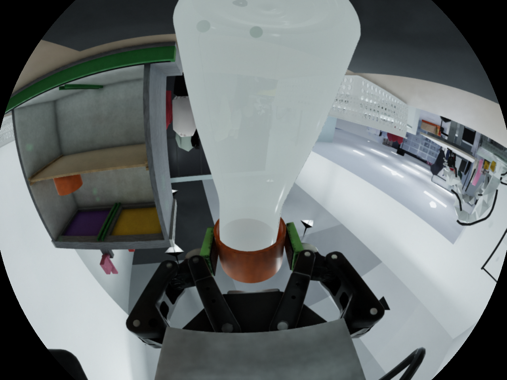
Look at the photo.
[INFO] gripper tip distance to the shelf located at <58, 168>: 33.9 centimetres
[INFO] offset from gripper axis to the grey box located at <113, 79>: Left: 21.6 centimetres, up: 18.7 centimetres
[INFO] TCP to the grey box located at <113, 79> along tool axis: 11.7 centimetres
